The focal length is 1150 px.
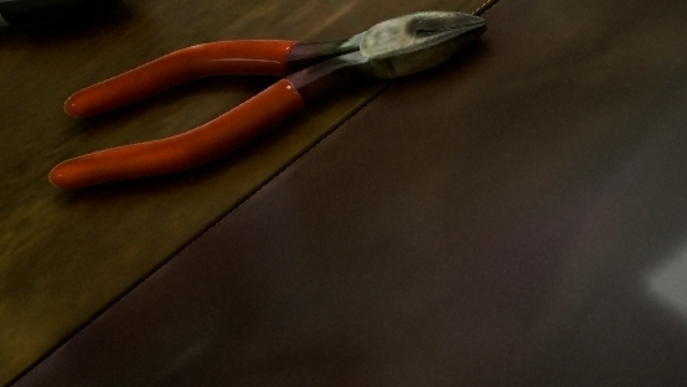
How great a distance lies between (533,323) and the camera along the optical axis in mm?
260

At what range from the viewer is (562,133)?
0.294 m

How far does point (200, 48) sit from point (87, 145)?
0.152ft

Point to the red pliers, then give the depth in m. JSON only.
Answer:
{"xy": [331, 65], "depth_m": 0.327}

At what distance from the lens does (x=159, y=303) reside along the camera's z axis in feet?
0.987

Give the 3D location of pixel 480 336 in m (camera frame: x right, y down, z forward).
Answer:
(0.031, 0.033, 0.262)

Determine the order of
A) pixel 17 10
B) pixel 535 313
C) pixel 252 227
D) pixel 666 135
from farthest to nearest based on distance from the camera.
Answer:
1. pixel 17 10
2. pixel 252 227
3. pixel 666 135
4. pixel 535 313

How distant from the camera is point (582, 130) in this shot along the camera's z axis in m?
0.292

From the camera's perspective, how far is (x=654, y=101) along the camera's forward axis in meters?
0.291

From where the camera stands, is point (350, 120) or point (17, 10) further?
point (17, 10)

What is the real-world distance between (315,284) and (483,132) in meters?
0.060

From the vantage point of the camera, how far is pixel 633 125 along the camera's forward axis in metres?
0.288

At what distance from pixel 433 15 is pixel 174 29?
0.327ft

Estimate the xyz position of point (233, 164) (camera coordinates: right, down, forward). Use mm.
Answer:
(-31, -8, 327)

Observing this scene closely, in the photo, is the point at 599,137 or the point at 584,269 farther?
the point at 599,137

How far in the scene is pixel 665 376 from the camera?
0.241m

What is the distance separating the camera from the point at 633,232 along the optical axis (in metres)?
0.267

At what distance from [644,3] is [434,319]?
111 mm
